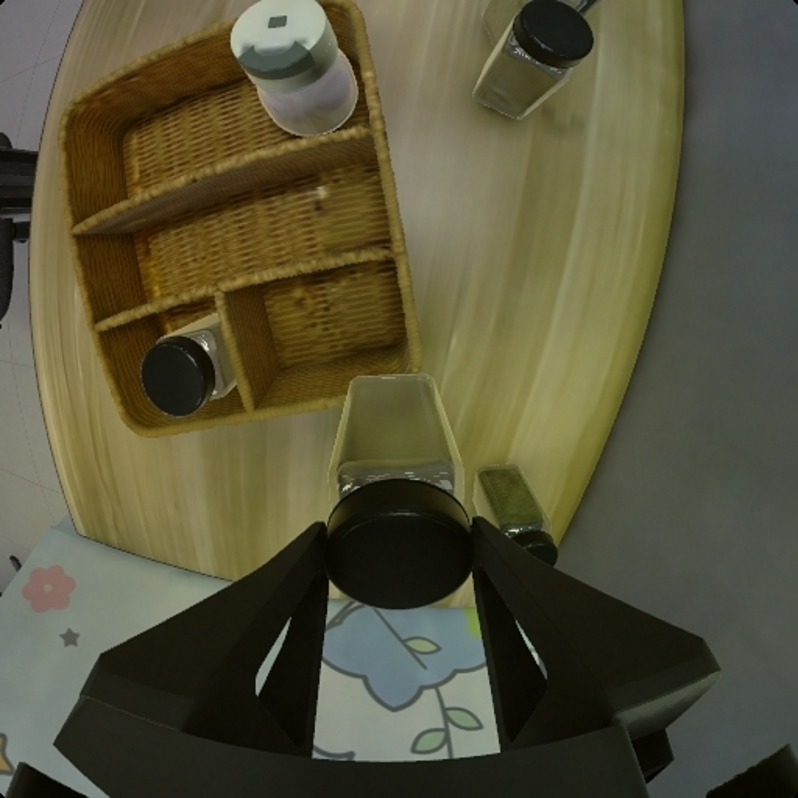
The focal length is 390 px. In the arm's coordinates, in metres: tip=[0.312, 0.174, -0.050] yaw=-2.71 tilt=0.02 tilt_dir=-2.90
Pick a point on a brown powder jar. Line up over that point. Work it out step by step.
Brown powder jar: at (511, 89)
Where the gripper would land: (397, 501)
Offset right in the image ≈ 0.083 m
Offset up in the image ≈ 0.189 m
Image right, in the arm's axes = (cos(yaw), sin(yaw)) = (cos(-2.71), sin(-2.71)) = (-0.908, -0.418)
Image up, in the arm's axes = (-sin(yaw), cos(yaw)) = (0.418, -0.908)
Move = offset right × image right + offset up × image up = 0.083 × (-0.908, -0.418) + 0.189 × (0.418, -0.908) = (0.004, -0.206) m
New position = tip + move = (0.312, 0.174) + (0.004, -0.206) = (0.316, -0.032) m
Length of the move = √(0.004² + (-0.206)²) = 0.206 m
Lined up before the move (within 0.02 m)? 0.206 ≥ 0.02, so no
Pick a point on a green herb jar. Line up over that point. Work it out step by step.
Green herb jar: at (501, 485)
Where the gripper would land: (397, 501)
Offset right in the image ≈ 0.086 m
Offset up in the image ≈ -0.105 m (measured in the arm's xy plane; from this camera angle, the point appears above the landing spot)
Image right, in the arm's axes = (cos(yaw), sin(yaw)) = (cos(-2.71), sin(-2.71)) = (-0.908, -0.418)
Image up, in the arm's axes = (-sin(yaw), cos(yaw)) = (0.418, -0.908)
Move = offset right × image right + offset up × image up = 0.086 × (-0.908, -0.418) + (-0.105) × (0.418, -0.908) = (-0.122, 0.059) m
New position = tip + move = (0.312, 0.174) + (-0.122, 0.059) = (0.190, 0.233) m
Length of the move = √((-0.122)² + 0.059²) = 0.136 m
Lined up before the move (within 0.02 m)? 0.136 ≥ 0.02, so no
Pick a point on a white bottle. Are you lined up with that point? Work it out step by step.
White bottle: at (295, 106)
Where the gripper would land: (397, 501)
Offset right in the image ≈ -0.048 m
Offset up in the image ≈ 0.166 m
Image right, in the arm's axes = (cos(yaw), sin(yaw)) = (cos(-2.71), sin(-2.71)) = (-0.908, -0.418)
Image up, in the arm's axes = (-sin(yaw), cos(yaw)) = (0.418, -0.908)
Move = offset right × image right + offset up × image up = -0.048 × (-0.908, -0.418) + 0.166 × (0.418, -0.908) = (0.113, -0.131) m
New position = tip + move = (0.312, 0.174) + (0.113, -0.131) = (0.425, 0.043) m
Length of the move = √(0.113² + (-0.131)²) = 0.173 m
Lined up (within 0.02 m)? 0.173 ≥ 0.02, so no
